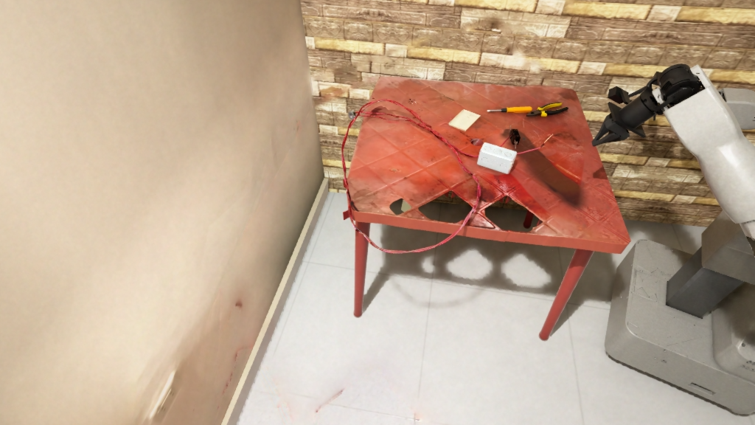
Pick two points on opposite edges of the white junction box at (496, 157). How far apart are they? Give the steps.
Physical span ≈ 11.0 cm
Opposite edges: (479, 152), (513, 163)
Span in pixels = √((513 - 479)² + (163 - 152)²) = 36 px
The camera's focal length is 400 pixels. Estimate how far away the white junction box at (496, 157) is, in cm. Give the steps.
Distance from the camera = focal length × physical span / span in pixels = 400 × 11.0 / 36 = 122.2 cm
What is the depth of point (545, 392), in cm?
153.0
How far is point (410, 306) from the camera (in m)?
1.781
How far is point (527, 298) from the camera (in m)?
1.805
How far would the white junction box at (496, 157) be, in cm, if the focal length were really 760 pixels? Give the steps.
Distance from the camera = focal length × physical span / span in pixels = 760 × 11.0 / 36 = 232.2 cm
